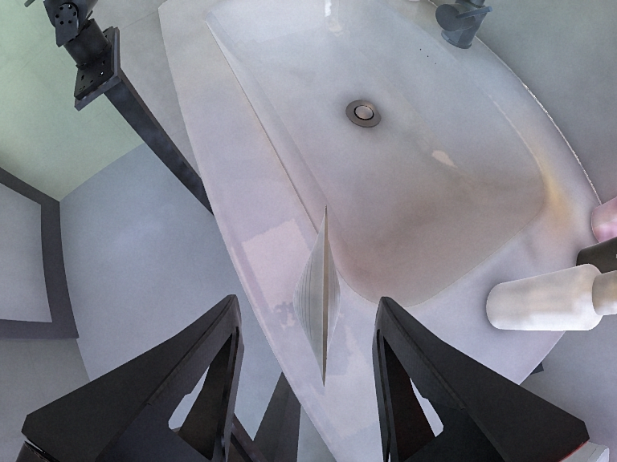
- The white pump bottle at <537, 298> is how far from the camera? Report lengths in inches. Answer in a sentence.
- The white pump bottle at <537, 298> is at a depth of 5.0 in.
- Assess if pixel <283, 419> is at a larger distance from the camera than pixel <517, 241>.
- yes
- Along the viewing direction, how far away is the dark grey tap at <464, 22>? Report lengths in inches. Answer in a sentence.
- From the look of it, the dark grey tap at <464, 22> is 9.1 in from the camera.
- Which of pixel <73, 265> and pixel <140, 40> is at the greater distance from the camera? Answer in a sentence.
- Out of pixel <73, 265> and pixel <140, 40>, the one further from the camera is pixel <73, 265>.
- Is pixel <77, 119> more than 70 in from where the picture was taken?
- no
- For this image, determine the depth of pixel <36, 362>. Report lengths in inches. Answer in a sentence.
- From where the picture was taken, pixel <36, 362> is about 20.8 in away.
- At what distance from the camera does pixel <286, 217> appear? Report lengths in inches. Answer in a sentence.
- In this image, the depth of pixel <286, 217> is roughly 8.4 in.
